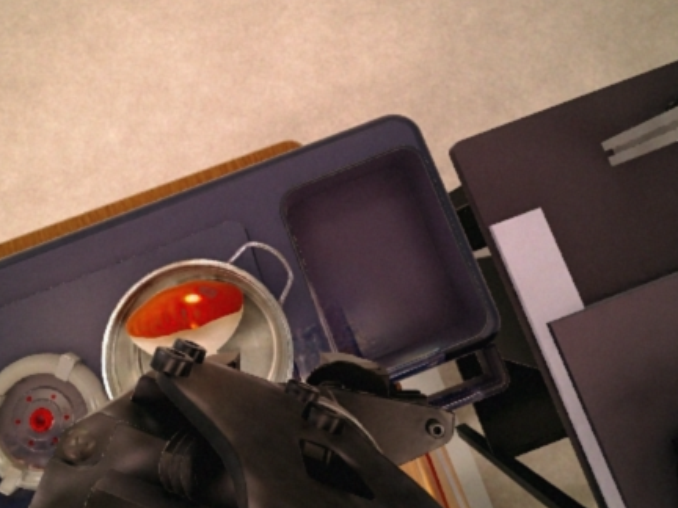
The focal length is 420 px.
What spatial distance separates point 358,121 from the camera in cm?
104.6

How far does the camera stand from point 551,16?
1.14 metres

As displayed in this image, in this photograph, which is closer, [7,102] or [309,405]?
[309,405]

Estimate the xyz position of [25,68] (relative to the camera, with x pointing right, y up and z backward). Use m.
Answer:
(-0.775, 0.462, -0.943)

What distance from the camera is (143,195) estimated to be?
302 millimetres

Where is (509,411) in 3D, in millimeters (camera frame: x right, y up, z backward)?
(307, -293, -844)

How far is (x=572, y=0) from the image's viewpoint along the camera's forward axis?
1149 millimetres

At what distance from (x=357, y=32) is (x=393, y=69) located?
13.1 cm

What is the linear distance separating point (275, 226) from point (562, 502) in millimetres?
640

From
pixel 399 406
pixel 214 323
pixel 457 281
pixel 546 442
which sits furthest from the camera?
pixel 546 442

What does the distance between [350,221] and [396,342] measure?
0.09 m

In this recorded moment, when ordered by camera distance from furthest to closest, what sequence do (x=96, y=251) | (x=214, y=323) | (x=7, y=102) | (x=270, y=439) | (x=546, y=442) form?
(x=7, y=102), (x=546, y=442), (x=96, y=251), (x=214, y=323), (x=270, y=439)

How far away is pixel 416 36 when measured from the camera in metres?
1.09

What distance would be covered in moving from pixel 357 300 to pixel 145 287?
146 millimetres

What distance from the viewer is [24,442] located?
0.753ft

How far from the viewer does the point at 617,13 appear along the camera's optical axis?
116.2 centimetres

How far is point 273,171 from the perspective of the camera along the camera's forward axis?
27.3 centimetres

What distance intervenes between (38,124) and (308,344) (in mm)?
1047

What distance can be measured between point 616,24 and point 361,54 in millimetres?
626

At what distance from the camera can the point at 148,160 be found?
96.5 centimetres

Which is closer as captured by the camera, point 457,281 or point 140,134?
point 457,281

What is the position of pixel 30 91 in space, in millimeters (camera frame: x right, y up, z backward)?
(-759, 401, -940)

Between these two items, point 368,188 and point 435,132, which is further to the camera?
point 435,132
